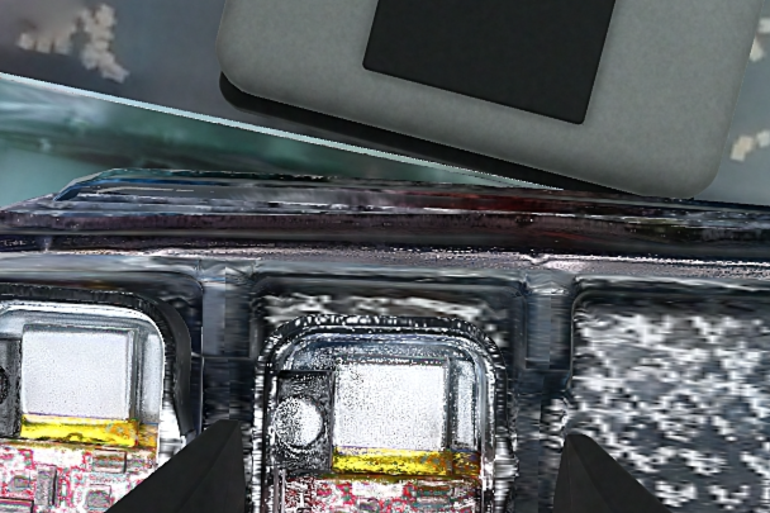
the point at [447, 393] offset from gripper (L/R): 0.007 m to the right
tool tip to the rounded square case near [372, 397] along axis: 0.017 m
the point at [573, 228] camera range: 0.142 m
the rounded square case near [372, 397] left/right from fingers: 0.005 m to the left
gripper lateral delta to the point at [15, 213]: 0.064 m to the left
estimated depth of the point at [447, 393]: 0.134 m
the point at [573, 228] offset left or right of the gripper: 0.027 m to the right
